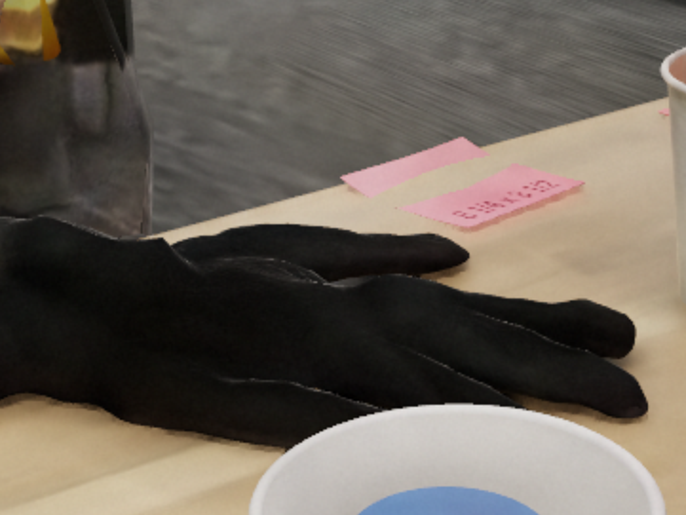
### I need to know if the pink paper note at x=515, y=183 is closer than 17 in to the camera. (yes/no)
no

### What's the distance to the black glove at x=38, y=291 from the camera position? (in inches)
roughly 26.8 in

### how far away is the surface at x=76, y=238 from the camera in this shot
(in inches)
roughly 27.0 in

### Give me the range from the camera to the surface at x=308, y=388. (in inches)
roughly 25.1 in

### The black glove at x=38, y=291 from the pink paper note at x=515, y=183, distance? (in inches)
roughly 9.8 in

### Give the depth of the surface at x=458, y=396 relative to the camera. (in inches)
roughly 24.8 in

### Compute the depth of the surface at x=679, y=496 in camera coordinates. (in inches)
roughly 23.4 in

